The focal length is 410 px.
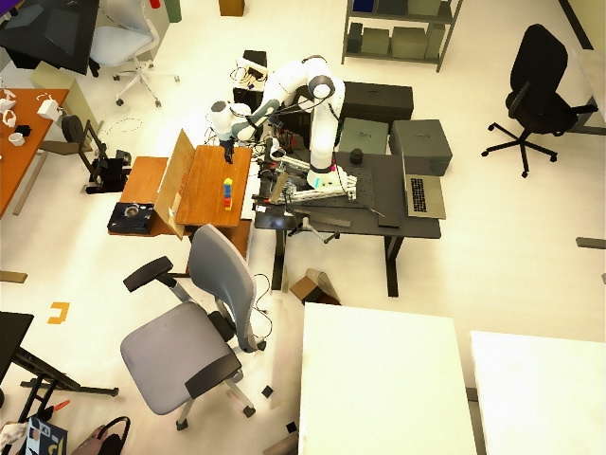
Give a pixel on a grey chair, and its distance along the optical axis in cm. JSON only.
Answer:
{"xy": [183, 346], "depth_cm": 202.3}

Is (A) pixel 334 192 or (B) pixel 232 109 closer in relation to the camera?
(B) pixel 232 109

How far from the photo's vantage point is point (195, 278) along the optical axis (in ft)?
6.73

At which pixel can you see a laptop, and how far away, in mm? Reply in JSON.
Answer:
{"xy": [420, 201], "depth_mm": 2286}

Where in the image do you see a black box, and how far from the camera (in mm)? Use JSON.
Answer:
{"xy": [144, 215], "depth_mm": 2324}

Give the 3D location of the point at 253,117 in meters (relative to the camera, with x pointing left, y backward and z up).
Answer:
(0.210, -1.735, 0.467)

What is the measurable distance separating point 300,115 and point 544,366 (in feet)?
7.63

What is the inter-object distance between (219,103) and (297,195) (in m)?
0.67

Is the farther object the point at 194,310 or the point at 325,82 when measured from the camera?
the point at 194,310

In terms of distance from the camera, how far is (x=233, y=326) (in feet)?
7.16

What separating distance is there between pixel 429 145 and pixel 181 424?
2.64 m

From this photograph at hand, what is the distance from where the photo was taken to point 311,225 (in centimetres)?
219.4

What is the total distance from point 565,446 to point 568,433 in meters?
0.06

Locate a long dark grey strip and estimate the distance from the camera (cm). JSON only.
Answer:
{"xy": [313, 217], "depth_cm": 220.4}

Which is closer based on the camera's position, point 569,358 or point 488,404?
point 488,404

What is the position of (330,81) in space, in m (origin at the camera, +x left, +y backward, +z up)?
(-0.115, -1.689, 0.599)

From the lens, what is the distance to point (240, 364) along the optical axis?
1724mm

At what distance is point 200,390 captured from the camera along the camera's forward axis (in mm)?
1651

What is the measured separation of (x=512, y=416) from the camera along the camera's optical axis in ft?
5.59

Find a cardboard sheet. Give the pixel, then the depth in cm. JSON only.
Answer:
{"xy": [168, 192], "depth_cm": 220.6}

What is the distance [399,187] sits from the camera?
93.12 inches

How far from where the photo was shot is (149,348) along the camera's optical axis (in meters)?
2.01
